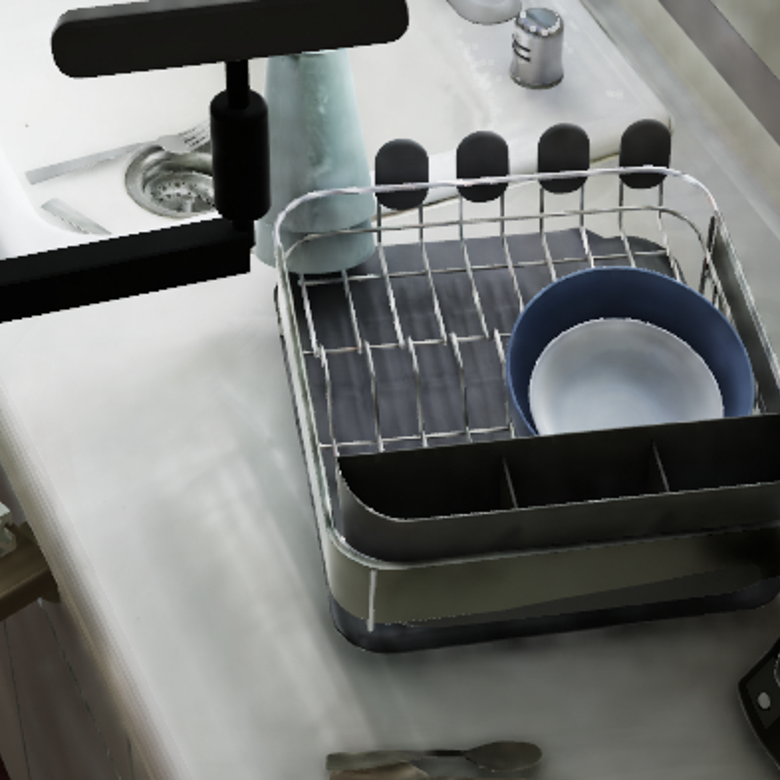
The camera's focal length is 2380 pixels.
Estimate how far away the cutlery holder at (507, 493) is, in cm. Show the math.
Real size: about 7.0 cm
Edges: (572, 433), (584, 541)
Apparent size = sqrt((584 - 572)^2 + (541 - 433)^2) = 109 px
Depth = focal length * real size / apparent size = 2380 * 7.0 / 109 = 152.8 cm
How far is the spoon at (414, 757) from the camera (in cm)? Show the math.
Real size: about 13.5 cm
Edges: (325, 757), (541, 757)
Apparent size = 541 - 325 = 216 px
Depth = focal length * real size / apparent size = 2380 * 13.5 / 216 = 148.8 cm
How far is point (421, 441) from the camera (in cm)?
165.6
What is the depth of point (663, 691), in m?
1.553
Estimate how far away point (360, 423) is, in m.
1.662
